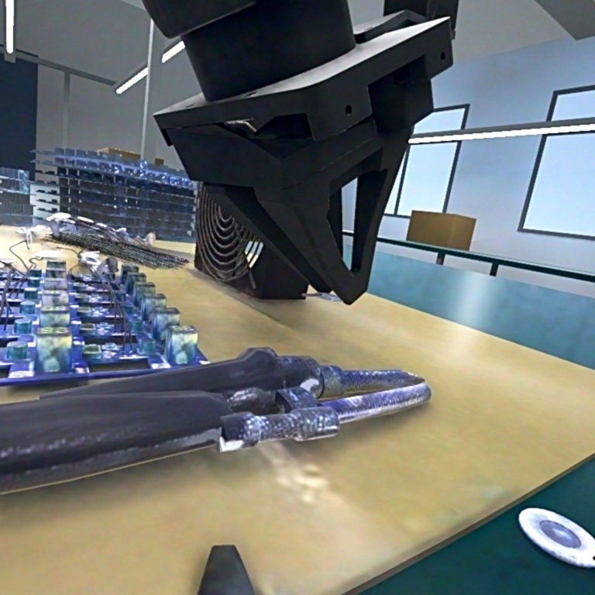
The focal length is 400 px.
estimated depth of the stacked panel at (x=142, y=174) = 0.540 metres
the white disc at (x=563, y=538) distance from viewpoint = 0.088 metres
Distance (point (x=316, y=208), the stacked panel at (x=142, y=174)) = 0.477 metres
